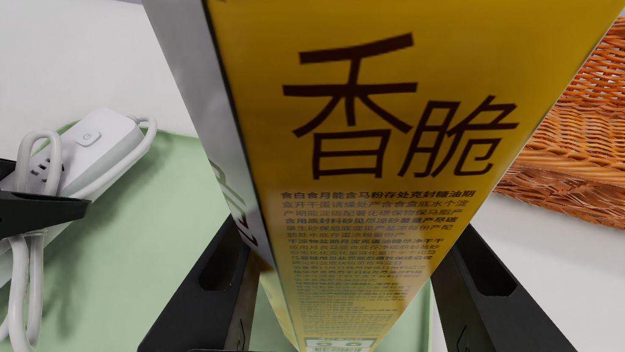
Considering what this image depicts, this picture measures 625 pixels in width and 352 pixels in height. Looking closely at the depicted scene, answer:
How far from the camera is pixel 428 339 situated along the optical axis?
0.207 meters

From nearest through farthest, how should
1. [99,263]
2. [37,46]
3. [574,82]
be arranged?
[99,263] < [574,82] < [37,46]

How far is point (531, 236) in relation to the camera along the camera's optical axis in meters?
0.266

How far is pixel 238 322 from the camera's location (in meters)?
0.074

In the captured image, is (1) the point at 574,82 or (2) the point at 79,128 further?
(1) the point at 574,82

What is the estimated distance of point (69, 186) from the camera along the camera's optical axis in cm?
24.0

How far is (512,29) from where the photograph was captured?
0.032m

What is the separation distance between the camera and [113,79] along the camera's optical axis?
1.331 feet

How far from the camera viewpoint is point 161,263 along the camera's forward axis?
0.258 meters

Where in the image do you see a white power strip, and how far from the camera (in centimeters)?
[90,140], 26.1 centimeters

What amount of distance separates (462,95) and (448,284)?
64 millimetres

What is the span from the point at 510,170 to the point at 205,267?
23.2 centimetres

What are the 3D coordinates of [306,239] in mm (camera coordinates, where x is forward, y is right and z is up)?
(67, -1, -13)

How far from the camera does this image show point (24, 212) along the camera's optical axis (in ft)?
0.625

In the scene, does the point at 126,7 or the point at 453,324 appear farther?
the point at 126,7

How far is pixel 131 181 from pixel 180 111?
0.333 feet

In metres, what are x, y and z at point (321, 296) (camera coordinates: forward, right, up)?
(0.097, 0.003, -0.036)

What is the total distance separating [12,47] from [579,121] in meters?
0.705
